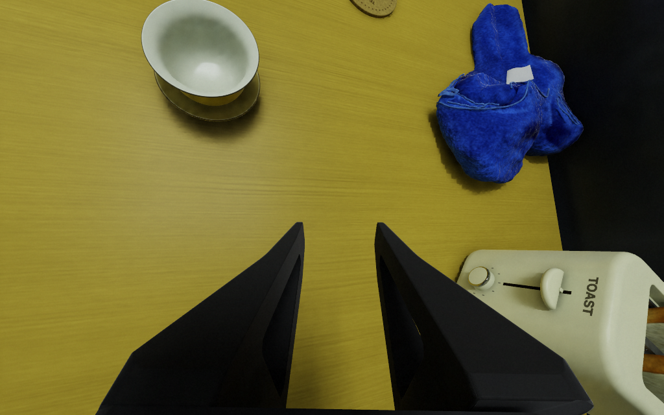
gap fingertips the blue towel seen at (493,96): 35.0 centimeters
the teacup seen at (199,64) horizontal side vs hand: left
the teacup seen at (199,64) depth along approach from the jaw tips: 20.5 centimeters
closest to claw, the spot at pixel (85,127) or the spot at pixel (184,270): the spot at pixel (184,270)
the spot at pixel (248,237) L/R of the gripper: left
